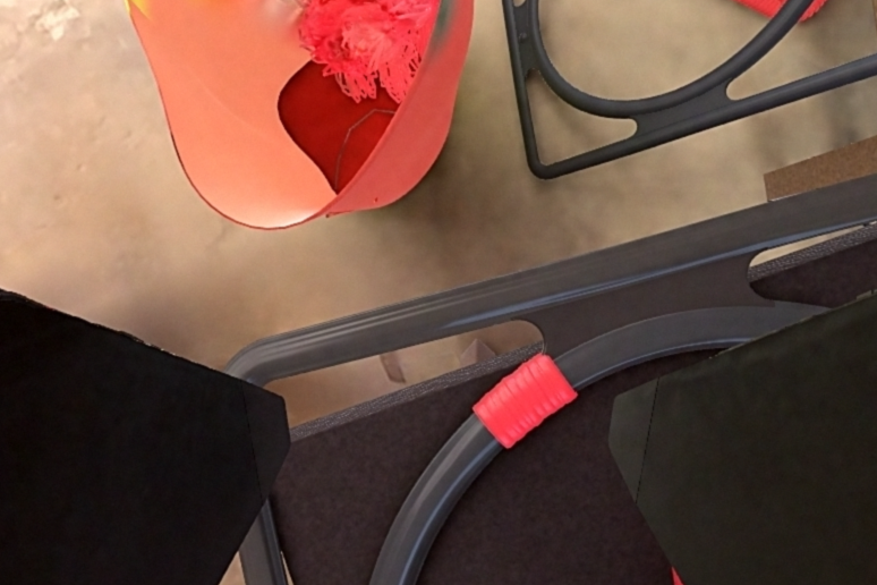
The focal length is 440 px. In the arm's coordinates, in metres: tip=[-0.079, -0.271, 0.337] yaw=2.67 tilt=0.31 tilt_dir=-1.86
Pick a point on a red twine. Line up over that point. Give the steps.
Red twine: pixel (330, 52)
Spot straight below the gripper: (473, 291)
Gap right in the image ≈ -0.133 m
Gap up in the image ≈ 0.230 m
Image right, in the arm's axes = (cos(yaw), sin(yaw)) = (cos(2.67), sin(2.67)) = (-0.891, 0.454)
Image up, in the arm's axes = (-sin(yaw), cos(yaw)) = (-0.454, -0.891)
Move = gap right × image right + gap up × image up = -0.133 × (-0.891, 0.454) + 0.230 × (-0.454, -0.891) = (0.014, -0.265) m
New position = tip + move = (-0.079, -0.271) + (0.014, -0.265) = (-0.065, -0.536) m
Length of the move = √(0.014² + (-0.265)²) = 0.265 m
Already lined up (within 0.02 m)? 0.265 ≥ 0.02, so no
